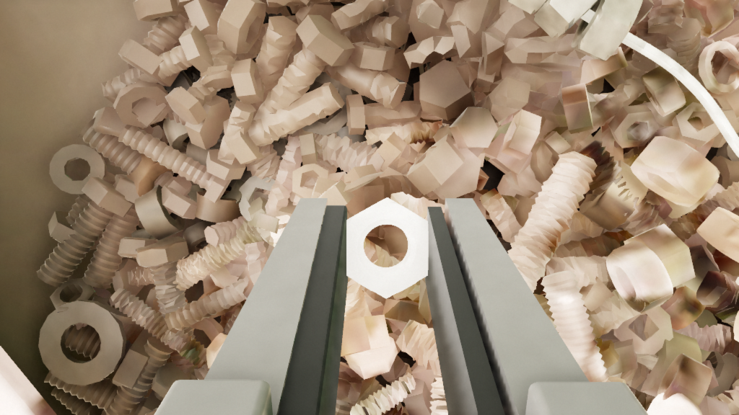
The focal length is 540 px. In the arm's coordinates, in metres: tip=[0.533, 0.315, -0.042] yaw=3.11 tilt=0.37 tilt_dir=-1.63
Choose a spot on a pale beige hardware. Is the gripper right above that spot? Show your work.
Pale beige hardware: pixel (307, 122)
Spot straight below the gripper: (379, 226)
Offset right in the image ~ -0.019 m
Offset up in the image ~ 0.027 m
Image right, in the arm's axes = (cos(yaw), sin(yaw)) = (cos(3.11), sin(3.11)) = (-1.000, 0.032)
Image up, in the arm's axes = (-sin(yaw), cos(yaw)) = (-0.032, -1.000)
Move = offset right * image right + offset up * image up = -0.019 * (-1.000, 0.032) + 0.027 * (-0.032, -1.000) = (0.018, -0.028) m
New position = tip + move = (0.533, 0.315) + (0.018, -0.028) = (0.551, 0.287) m
Length of the move = sqrt(0.018**2 + (-0.028)**2) = 0.033 m
Lined up (within 0.02 m)? 0.033 >= 0.02, so no
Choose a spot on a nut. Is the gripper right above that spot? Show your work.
Nut: pixel (647, 282)
Spot straight below the gripper: (379, 226)
Offset right in the image ~ 0.050 m
Offset up in the image ~ -0.009 m
Image right, in the arm's axes = (cos(yaw), sin(yaw)) = (cos(3.11), sin(3.11)) = (-1.000, 0.032)
Image up, in the arm's axes = (-sin(yaw), cos(yaw)) = (-0.032, -1.000)
Move = offset right * image right + offset up * image up = 0.050 * (-1.000, 0.032) + (-0.009) * (-0.032, -1.000) = (-0.050, 0.011) m
New position = tip + move = (0.533, 0.315) + (-0.050, 0.011) = (0.483, 0.326) m
Length of the move = sqrt((-0.050)**2 + 0.011**2) = 0.051 m
Lined up (within 0.02 m)? 0.051 >= 0.02, so no
